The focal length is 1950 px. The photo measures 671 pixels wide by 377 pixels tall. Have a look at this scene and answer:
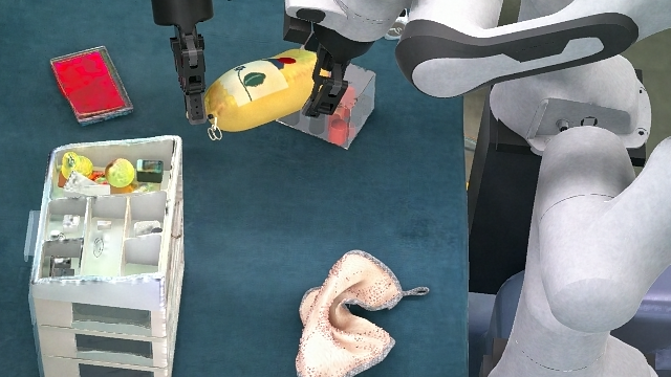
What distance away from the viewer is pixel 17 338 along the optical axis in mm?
2389

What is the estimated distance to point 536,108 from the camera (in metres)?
2.611

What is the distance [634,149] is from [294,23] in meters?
0.685

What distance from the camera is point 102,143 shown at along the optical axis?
2309 millimetres

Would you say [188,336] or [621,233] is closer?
[621,233]

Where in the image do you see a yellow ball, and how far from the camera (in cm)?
[120,178], 228.6 cm

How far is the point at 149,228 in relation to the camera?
2253mm

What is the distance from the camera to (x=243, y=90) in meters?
2.400

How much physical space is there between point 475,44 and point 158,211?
46.2 centimetres

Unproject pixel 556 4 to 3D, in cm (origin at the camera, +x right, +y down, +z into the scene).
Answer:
(28.4, -23.7, 250.6)

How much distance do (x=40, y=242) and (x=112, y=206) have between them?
0.322ft

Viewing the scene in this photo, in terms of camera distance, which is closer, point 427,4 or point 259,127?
point 427,4

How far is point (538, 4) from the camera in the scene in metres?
2.514

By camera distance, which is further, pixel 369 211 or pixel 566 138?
pixel 369 211

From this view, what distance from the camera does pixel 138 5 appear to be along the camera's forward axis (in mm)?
2786

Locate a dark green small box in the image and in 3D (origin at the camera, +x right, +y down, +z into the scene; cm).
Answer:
[152, 170], at (-21.6, -2.2, 230.3)

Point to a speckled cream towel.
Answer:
(325,328)

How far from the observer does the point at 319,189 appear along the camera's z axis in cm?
258.7

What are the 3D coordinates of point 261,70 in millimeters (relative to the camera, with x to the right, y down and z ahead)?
(-92, -147, 2420)

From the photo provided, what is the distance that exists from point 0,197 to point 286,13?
1.883ft

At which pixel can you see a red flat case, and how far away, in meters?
(89, 95), 2.647 meters
